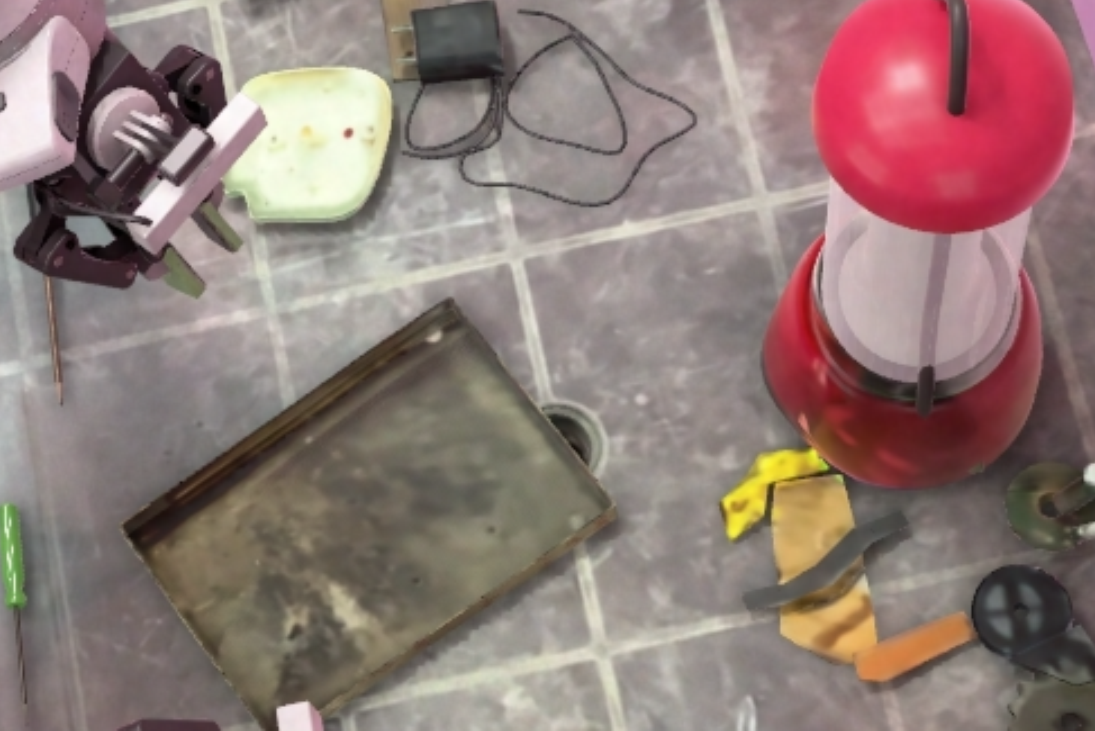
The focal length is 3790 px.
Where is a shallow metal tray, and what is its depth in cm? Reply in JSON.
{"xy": [419, 484], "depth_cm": 206.7}
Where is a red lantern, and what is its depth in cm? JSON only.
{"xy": [880, 304], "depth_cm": 187.4}
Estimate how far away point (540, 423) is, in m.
2.075
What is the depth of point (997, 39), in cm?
175.3
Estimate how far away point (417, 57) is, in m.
2.144
